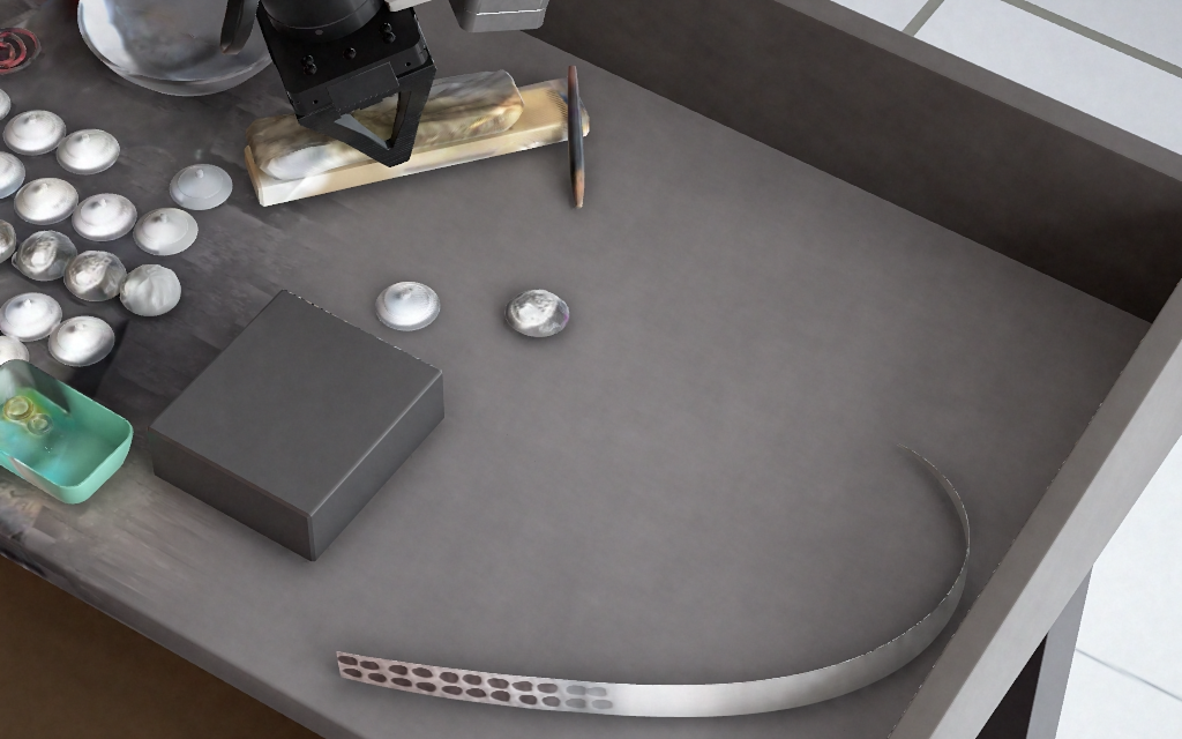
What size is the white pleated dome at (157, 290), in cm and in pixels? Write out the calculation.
Actual size ~ 2.8 cm
Edge pixels: (120, 290), (181, 290)
Apparent size = 181 - 120 = 61 px
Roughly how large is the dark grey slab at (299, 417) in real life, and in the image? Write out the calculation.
Actual size ~ 10.6 cm
Edge pixels: (217, 510), (373, 335)
Apparent size = sqrt((373 - 217)**2 + (510 - 335)**2) = 234 px
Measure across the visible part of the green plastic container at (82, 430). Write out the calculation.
Actual size ~ 4.7 cm
Edge pixels: (23, 479), (75, 390)
Apparent size = sqrt((75 - 23)**2 + (479 - 390)**2) = 103 px
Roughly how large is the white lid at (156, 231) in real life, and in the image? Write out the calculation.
Actual size ~ 3.0 cm
Edge pixels: (133, 231), (197, 231)
Apparent size = 197 - 133 = 64 px
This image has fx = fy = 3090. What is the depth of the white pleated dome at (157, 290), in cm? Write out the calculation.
Depth = focal length * actual size / apparent size = 3090 * 2.8 / 61 = 141.8 cm
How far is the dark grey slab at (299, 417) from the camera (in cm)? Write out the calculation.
Depth = focal length * actual size / apparent size = 3090 * 10.6 / 234 = 140.0 cm
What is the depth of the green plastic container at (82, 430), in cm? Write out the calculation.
Depth = focal length * actual size / apparent size = 3090 * 4.7 / 103 = 141.0 cm
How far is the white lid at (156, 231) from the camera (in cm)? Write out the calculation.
Depth = focal length * actual size / apparent size = 3090 * 3.0 / 64 = 144.8 cm
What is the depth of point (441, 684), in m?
1.293
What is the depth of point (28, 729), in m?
1.459
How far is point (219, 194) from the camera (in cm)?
148.7
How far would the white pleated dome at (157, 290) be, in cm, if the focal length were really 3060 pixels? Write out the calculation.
Depth = focal length * actual size / apparent size = 3060 * 2.8 / 61 = 140.5 cm
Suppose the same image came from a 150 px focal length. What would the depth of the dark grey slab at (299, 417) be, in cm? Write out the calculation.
Depth = focal length * actual size / apparent size = 150 * 10.6 / 234 = 6.8 cm
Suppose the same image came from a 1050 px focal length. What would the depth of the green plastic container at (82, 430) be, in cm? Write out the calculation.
Depth = focal length * actual size / apparent size = 1050 * 4.7 / 103 = 47.9 cm
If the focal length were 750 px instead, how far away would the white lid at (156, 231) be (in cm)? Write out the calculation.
Depth = focal length * actual size / apparent size = 750 * 3.0 / 64 = 35.2 cm
